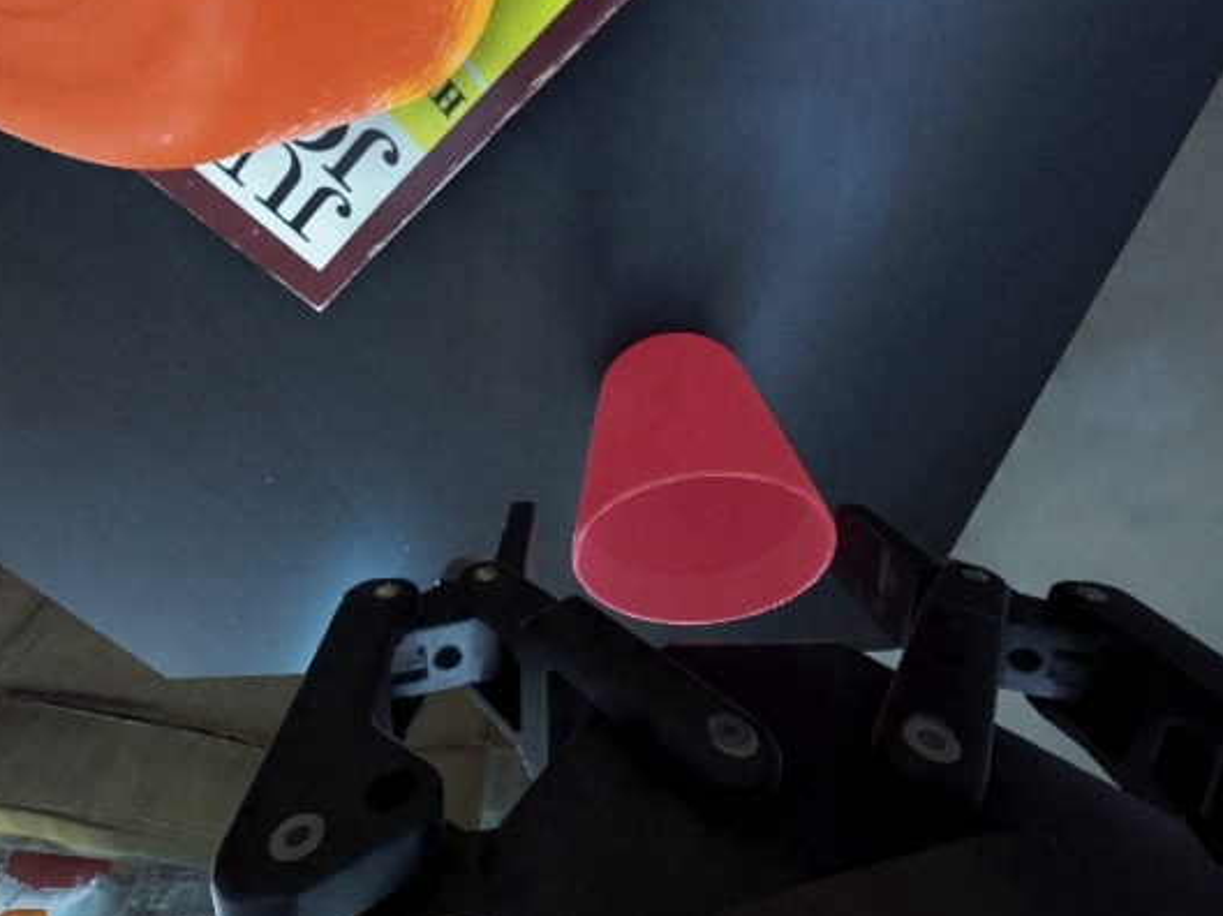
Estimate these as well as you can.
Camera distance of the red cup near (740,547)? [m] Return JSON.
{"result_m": 0.193}
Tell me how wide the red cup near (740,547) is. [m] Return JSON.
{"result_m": 0.072}
